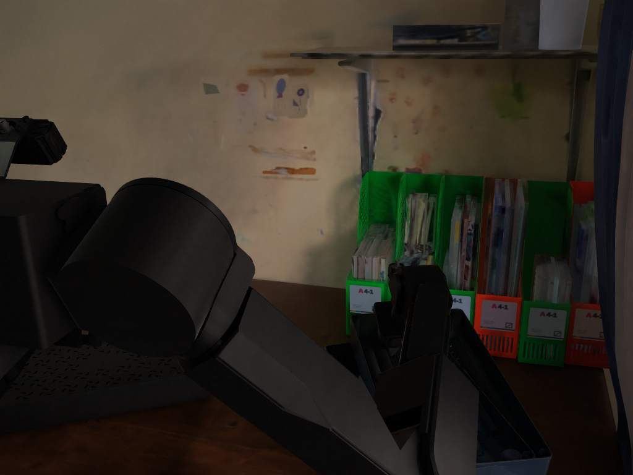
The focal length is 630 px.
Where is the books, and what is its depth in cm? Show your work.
Position in the image: (408, 243)
Edge pixels: (406, 255), (411, 189)
Apparent size = √((411 − 406)² + (255 − 189)²) = 66 px
True size ≈ 16.5 cm
Depth = focal length × true size ÷ apparent size = 630 × 16.5 ÷ 66 = 157.5 cm
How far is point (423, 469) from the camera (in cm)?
63.2
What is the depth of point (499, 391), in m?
1.080
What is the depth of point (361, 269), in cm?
144.8
